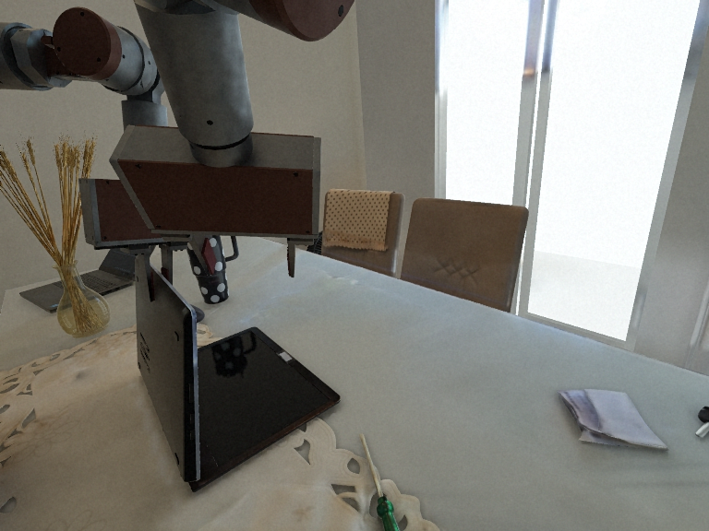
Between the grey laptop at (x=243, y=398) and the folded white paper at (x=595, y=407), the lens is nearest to the folded white paper.
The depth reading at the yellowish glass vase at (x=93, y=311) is 83.8 centimeters.
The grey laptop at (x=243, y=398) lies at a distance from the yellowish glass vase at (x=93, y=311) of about 51.7 centimeters.
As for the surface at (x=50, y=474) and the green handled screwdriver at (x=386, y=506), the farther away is the surface at (x=50, y=474).
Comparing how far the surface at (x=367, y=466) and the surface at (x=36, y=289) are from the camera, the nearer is the surface at (x=367, y=466).
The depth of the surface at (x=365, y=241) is 148.1 centimeters.
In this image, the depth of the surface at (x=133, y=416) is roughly 57.7 centimeters.
